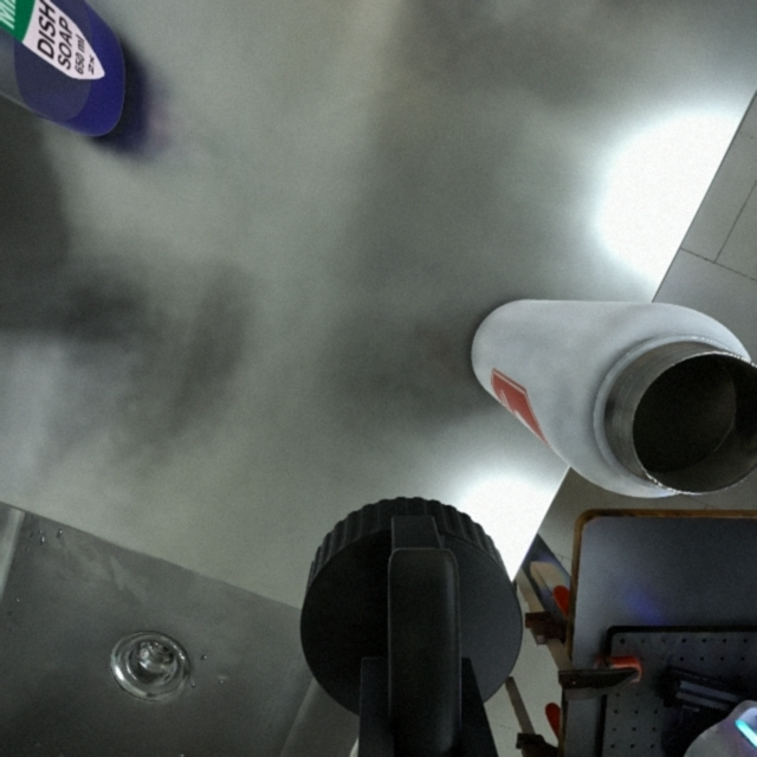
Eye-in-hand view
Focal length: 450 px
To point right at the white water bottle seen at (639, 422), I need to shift 146 millimetres right and 28 millimetres up.
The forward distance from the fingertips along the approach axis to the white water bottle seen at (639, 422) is 161 millimetres.
